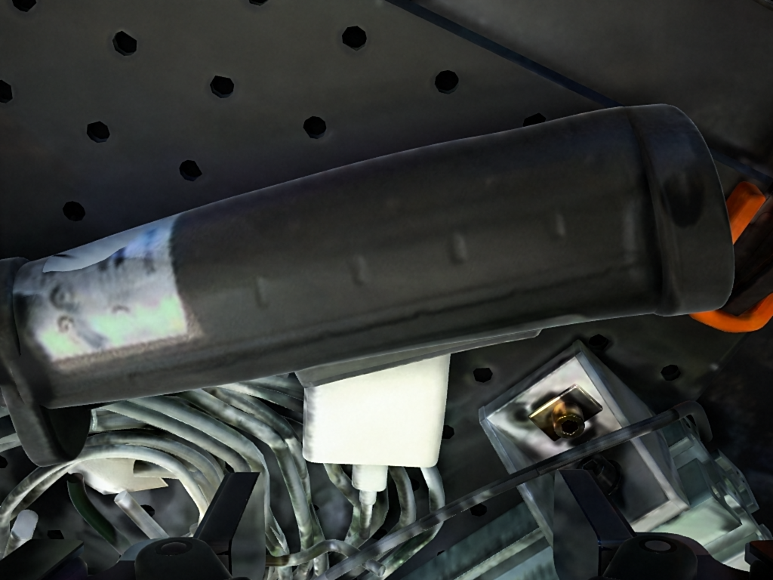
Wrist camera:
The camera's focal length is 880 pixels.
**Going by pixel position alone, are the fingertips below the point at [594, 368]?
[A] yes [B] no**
[A]

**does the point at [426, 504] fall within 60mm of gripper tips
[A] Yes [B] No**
[B]

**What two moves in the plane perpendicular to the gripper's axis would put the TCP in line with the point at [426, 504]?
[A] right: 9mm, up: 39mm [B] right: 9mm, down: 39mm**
[B]

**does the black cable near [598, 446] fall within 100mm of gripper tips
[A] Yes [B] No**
[A]

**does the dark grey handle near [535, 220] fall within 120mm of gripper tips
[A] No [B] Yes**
[B]

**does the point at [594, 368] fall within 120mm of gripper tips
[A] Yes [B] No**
[A]

